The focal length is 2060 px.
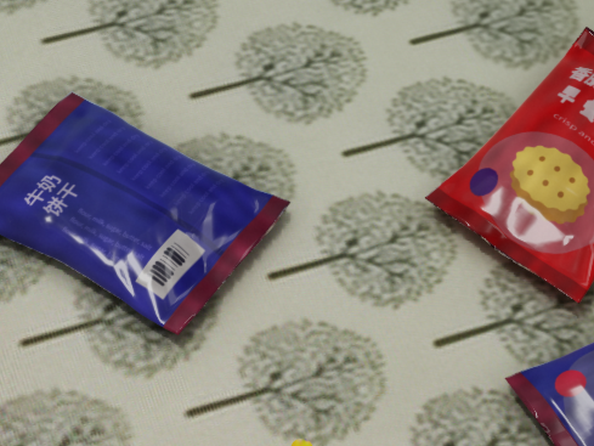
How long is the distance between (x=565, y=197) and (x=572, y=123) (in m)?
0.035

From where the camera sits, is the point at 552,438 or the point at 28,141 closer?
the point at 552,438

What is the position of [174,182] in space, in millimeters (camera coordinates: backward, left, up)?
(-726, 43, 14)

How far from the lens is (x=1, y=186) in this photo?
732 millimetres

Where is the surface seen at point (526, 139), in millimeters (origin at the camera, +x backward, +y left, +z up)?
(-744, -83, 30)

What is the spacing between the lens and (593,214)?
72.3 centimetres

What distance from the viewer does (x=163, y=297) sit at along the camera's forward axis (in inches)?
27.59

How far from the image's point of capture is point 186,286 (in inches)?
27.78

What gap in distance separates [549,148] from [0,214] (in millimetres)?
197

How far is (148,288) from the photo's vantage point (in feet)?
2.301

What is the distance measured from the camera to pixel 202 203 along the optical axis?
0.721 m

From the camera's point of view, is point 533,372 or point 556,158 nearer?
point 533,372

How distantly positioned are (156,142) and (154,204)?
0.031 m

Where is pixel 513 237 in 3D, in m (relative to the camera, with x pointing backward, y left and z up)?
(-0.723, -0.076, -0.005)

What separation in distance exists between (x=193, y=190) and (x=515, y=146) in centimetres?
11.8

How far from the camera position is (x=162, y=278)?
0.703 meters

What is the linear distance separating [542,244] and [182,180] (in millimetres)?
129

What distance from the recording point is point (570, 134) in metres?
0.745

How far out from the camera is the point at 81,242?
27.94 inches

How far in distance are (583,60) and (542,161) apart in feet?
0.200
